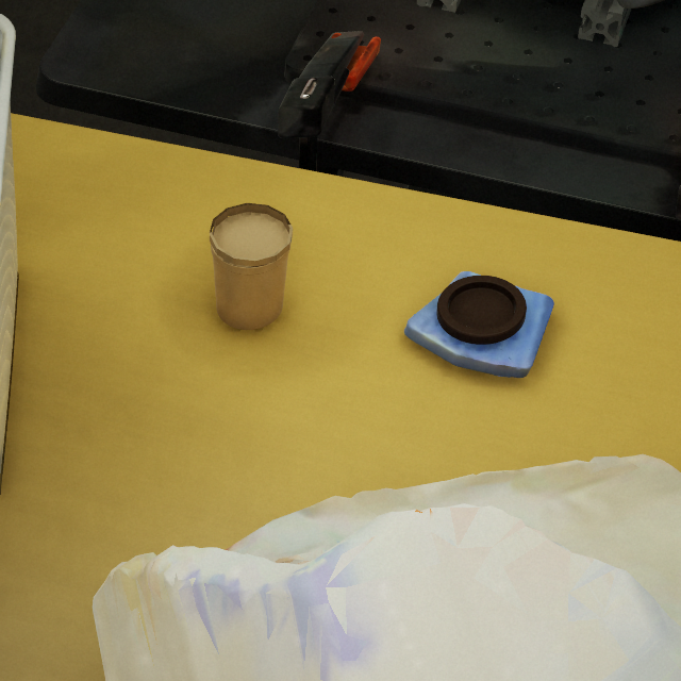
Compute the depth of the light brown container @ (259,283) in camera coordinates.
42.5 inches
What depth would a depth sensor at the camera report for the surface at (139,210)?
46.1 inches
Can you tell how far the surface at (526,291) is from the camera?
43.8 inches
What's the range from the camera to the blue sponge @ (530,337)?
43.0 inches
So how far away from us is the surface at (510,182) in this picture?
48.5 inches
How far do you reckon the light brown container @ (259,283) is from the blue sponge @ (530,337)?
5.6 inches
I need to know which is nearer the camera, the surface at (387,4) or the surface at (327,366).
the surface at (327,366)
